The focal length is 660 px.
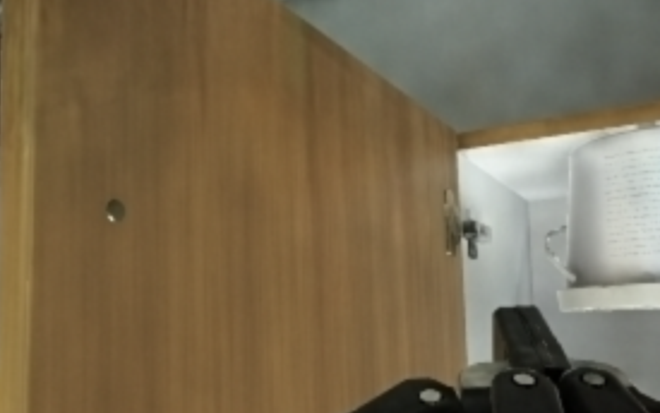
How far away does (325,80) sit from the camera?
424 millimetres

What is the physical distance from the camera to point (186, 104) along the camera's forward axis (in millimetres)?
309

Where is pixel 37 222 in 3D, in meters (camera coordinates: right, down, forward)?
(-0.100, 0.006, 0.235)

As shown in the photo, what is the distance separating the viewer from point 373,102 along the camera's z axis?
48.2 centimetres

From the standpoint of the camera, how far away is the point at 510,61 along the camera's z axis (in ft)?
3.21

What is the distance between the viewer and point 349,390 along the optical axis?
0.40 metres

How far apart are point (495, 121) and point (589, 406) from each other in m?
0.90

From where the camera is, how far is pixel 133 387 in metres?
0.26

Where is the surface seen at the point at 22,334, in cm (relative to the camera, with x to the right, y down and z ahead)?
(-10.2, 4.4, 22.5)

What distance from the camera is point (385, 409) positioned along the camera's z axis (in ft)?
0.37

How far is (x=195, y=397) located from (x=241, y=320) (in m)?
0.05

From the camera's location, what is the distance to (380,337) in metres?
0.45

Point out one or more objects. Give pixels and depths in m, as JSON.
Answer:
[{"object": "white wipes bucket", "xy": [656, 178], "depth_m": 0.557}]
